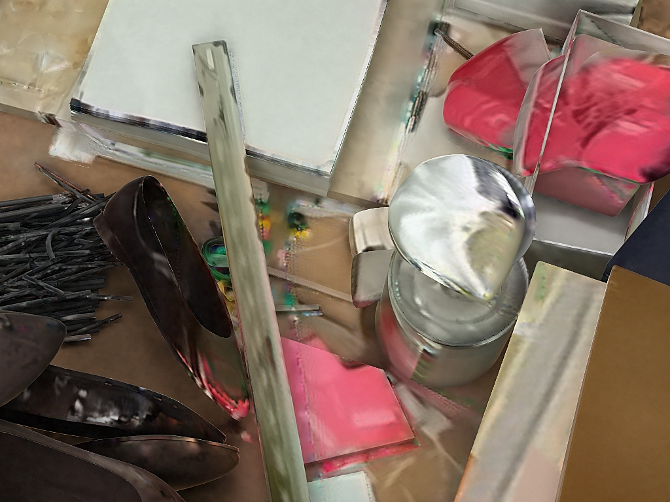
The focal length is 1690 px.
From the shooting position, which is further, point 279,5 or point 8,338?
point 279,5

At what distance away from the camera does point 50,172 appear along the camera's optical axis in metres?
1.663

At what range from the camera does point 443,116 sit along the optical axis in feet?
5.515

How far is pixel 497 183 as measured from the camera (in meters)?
1.422

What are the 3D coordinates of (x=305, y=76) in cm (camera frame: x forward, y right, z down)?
(164.9, -2.9, -17.0)

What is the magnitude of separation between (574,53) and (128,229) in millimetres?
475

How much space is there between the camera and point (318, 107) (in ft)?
5.363

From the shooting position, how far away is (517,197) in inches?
56.72

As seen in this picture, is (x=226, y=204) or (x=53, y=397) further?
(x=226, y=204)

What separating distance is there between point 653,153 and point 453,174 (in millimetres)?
271

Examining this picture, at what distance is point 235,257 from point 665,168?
415 mm

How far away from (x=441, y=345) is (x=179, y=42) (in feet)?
1.345

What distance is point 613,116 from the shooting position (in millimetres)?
1614

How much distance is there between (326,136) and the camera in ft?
5.318

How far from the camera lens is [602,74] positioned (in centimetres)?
165.0

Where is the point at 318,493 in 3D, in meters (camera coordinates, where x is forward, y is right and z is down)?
(1.531, -0.015, 0.220)

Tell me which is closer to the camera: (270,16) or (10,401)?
(10,401)
